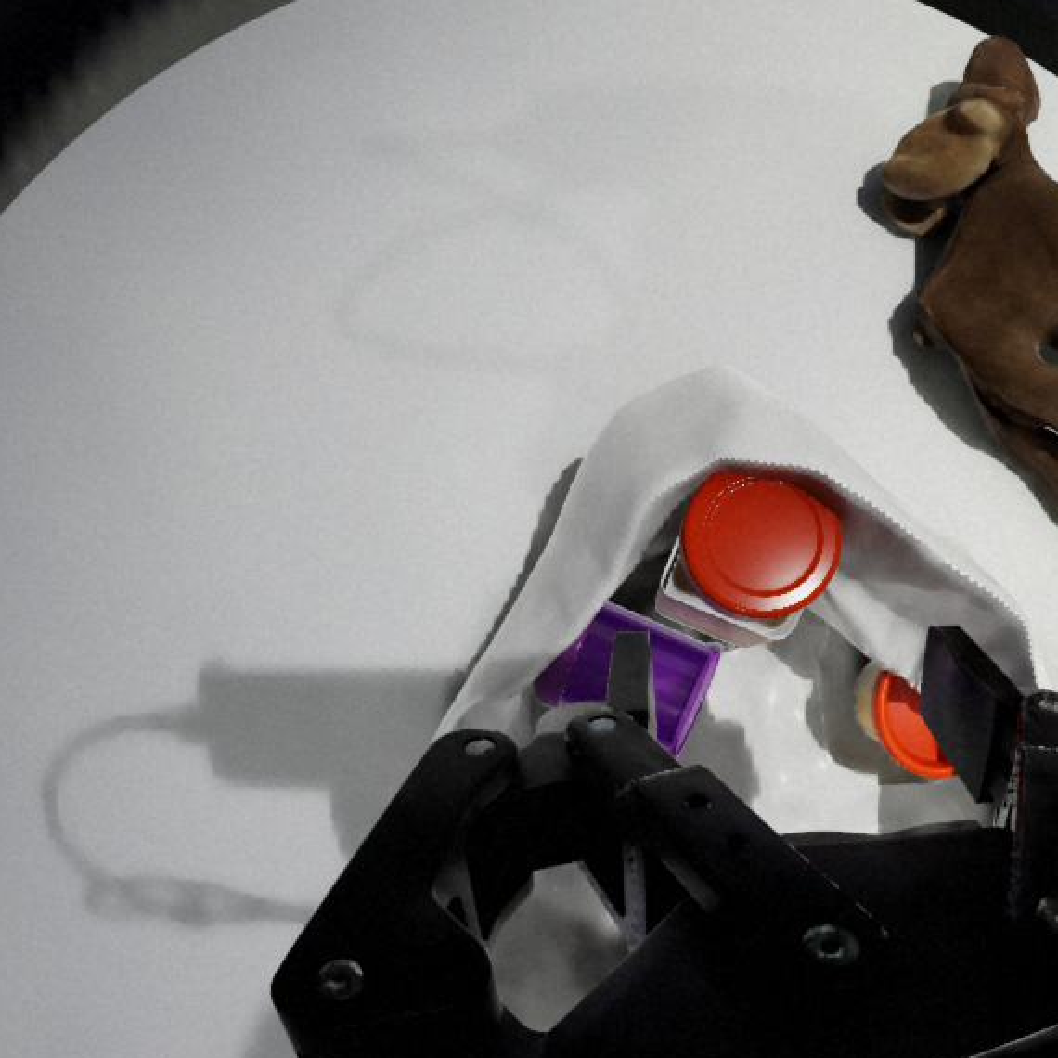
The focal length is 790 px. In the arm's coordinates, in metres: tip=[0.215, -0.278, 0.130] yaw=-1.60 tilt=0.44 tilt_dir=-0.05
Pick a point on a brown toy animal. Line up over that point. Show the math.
Brown toy animal: pixel (1010, 305)
Spot straight below the gripper: (721, 659)
Error right in the picture ≈ 0.121 m
Error up in the picture ≈ 0.138 m
Picture right, in the arm's axes = (cos(yaw), sin(yaw)) = (cos(-1.60), sin(-1.60)) = (-0.029, -1.000)
Picture up, in the arm's axes = (-sin(yaw), cos(yaw)) = (1.000, -0.029)
Move = error right * picture right + error up * picture up = 0.121 * (-0.029, -1.000) + 0.138 * (1.000, -0.029) = (0.134, -0.125) m
Goal = tip + move = (0.215, -0.278) + (0.134, -0.125) = (0.349, -0.403) m
Length of the move = sqrt(0.134^2 + (-0.125)^2) = 0.183 m
Lined up already (within 0.02 m)? 0.183 >= 0.02, so no
